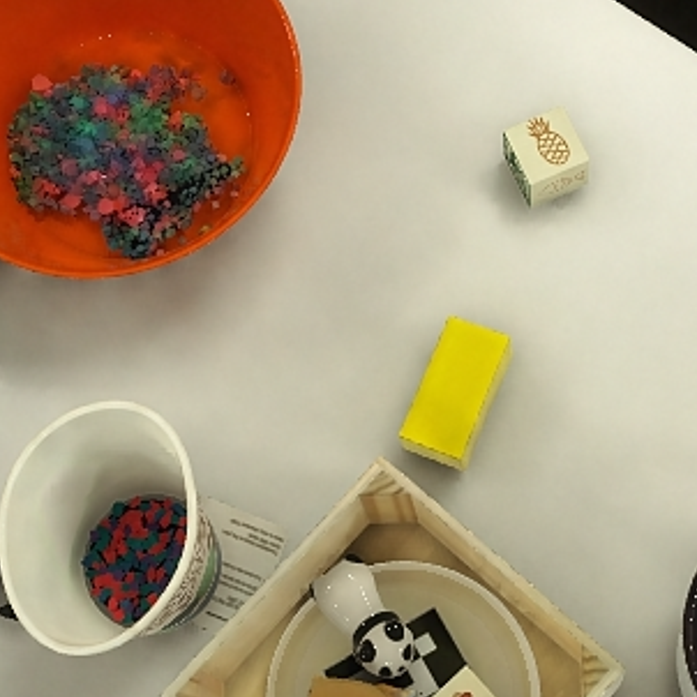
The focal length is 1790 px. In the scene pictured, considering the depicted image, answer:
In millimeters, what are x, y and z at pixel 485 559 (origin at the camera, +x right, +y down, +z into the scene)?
(56, 86, 728)

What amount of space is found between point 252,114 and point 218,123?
1.7cm

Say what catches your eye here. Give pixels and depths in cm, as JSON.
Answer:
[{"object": "orange bowl", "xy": [241, 35], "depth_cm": 83.8}, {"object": "paper cup", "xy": [77, 458], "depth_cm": 73.6}]

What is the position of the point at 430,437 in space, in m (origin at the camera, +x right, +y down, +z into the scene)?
(0.036, 0.038, 0.776)

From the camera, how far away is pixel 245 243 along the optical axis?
2.757ft

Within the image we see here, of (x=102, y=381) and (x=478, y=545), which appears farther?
(x=102, y=381)

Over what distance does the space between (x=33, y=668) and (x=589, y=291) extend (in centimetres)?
30.0

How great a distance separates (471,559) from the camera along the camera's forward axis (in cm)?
76.0

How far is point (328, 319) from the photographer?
826mm

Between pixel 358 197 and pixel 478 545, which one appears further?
pixel 358 197

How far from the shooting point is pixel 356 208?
0.840m

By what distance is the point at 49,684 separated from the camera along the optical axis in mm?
791

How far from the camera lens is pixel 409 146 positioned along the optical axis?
84.6 centimetres

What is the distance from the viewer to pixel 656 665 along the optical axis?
768 millimetres

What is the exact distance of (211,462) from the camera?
0.812m

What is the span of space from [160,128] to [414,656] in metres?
0.276

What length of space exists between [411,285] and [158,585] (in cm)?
17.9
